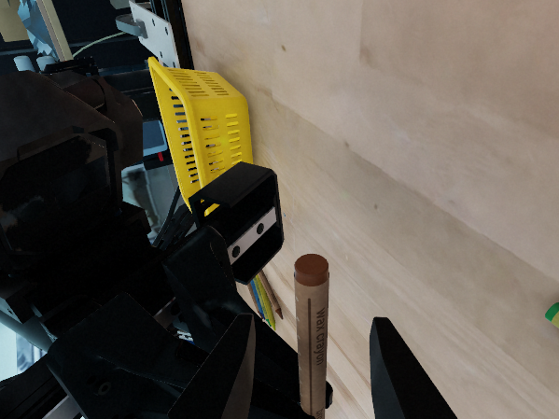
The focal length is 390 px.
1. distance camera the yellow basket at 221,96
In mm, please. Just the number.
351
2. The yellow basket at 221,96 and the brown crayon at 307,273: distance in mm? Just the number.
295
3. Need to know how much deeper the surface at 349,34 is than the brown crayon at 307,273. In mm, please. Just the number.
126
